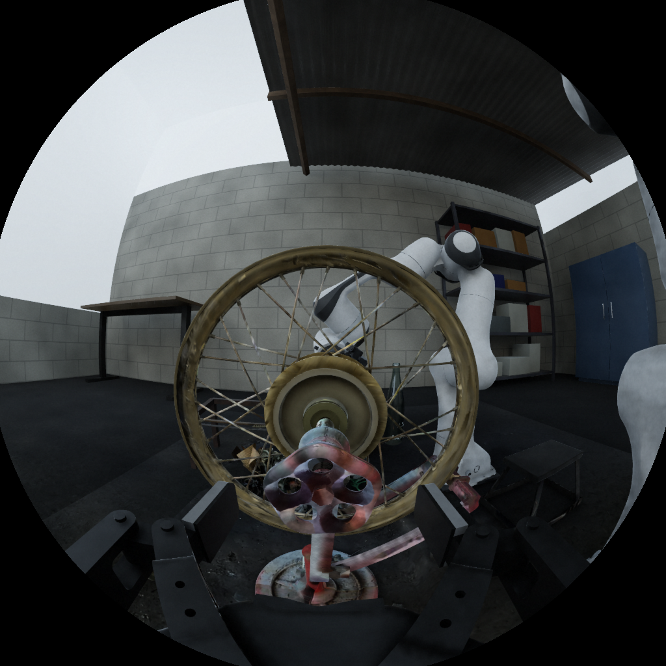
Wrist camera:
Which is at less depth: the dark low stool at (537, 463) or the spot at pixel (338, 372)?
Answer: spot at pixel (338, 372)
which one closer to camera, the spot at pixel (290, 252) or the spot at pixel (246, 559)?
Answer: spot at pixel (290, 252)
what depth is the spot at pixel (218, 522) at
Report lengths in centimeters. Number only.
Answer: 6.6
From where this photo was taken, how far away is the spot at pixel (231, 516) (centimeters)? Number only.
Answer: 7.9
